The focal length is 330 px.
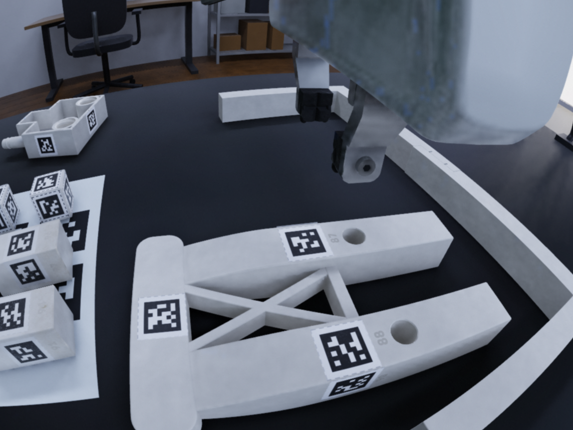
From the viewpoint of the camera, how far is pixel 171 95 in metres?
0.44

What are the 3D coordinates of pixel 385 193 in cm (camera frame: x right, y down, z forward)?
(9.0, -2.0, 29.4)

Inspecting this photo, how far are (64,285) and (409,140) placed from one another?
32.4 centimetres

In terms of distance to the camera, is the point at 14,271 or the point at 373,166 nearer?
the point at 373,166

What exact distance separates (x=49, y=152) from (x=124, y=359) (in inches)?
10.54

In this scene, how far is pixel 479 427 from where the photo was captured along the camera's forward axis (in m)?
0.11

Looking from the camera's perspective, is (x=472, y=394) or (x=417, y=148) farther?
(x=417, y=148)

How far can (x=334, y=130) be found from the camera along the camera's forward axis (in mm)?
387

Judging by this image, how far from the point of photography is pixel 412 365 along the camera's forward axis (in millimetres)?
147

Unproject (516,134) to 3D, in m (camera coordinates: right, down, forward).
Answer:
(0.051, -0.018, 0.061)

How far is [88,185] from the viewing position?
26.8 cm

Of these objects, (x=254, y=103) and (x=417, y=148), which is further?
(x=254, y=103)

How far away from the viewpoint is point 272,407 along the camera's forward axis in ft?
0.45

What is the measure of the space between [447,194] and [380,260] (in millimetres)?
123

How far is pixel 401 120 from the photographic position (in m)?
0.11

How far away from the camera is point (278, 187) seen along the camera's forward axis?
287 millimetres

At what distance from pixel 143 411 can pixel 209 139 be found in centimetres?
28.2
